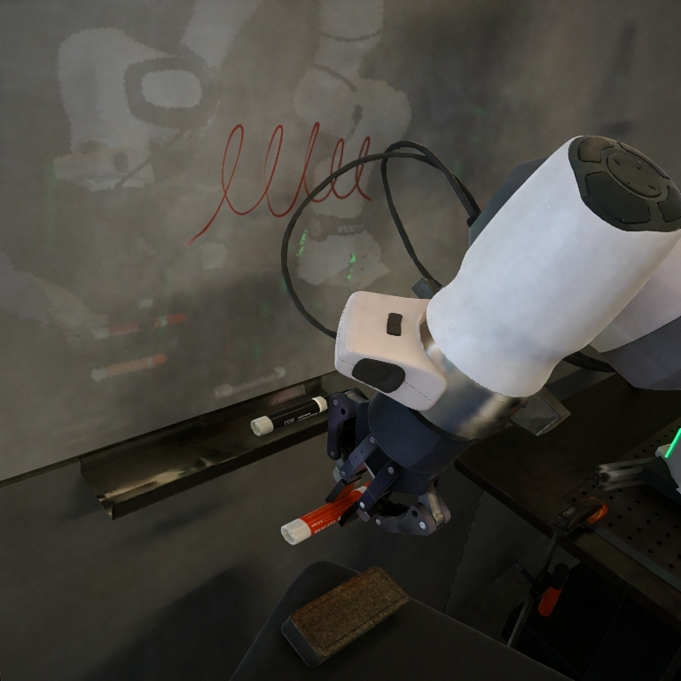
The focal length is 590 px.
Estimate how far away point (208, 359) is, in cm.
60.7
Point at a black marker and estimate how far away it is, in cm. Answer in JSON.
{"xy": [321, 405], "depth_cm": 68.9}
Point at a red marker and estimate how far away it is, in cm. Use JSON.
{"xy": [290, 531], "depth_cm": 47.8}
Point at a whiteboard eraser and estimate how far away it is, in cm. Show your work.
Position in the image: (359, 614)
Edges: (293, 647), (392, 579)
Size in the image = sqrt((392 - 293)^2 + (647 - 579)^2) = 120 px
True size ≈ 12.8 cm
Depth = focal length * true size / size in the image = 590 * 12.8 / 120 = 62.9 cm
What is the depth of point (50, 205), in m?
0.439
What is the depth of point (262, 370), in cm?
66.7
